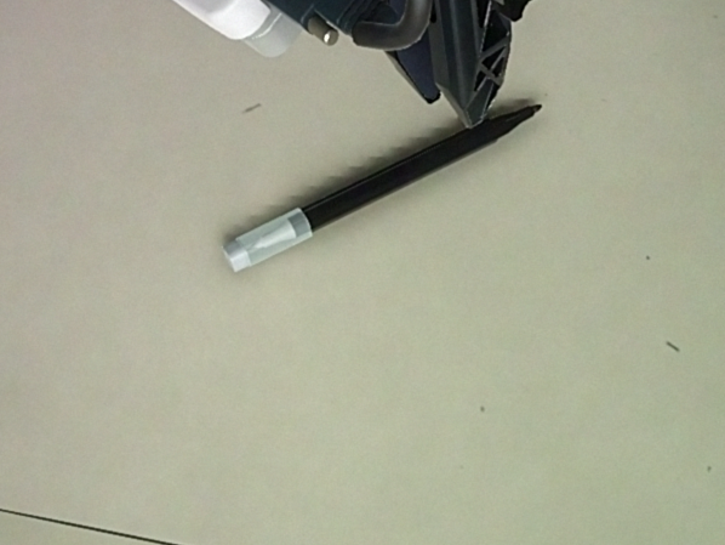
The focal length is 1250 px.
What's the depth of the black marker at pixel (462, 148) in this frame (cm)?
48.9 centimeters
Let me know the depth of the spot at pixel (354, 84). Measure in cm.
50.5 centimeters
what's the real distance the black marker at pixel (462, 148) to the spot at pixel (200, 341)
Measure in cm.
12.6 centimeters
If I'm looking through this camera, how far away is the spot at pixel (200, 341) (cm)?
47.1 centimeters
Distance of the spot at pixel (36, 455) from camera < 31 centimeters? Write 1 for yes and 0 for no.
0
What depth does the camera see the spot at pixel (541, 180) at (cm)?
49.9 centimeters
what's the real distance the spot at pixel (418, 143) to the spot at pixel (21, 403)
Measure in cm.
18.3 centimeters
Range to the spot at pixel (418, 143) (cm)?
49.9 centimeters
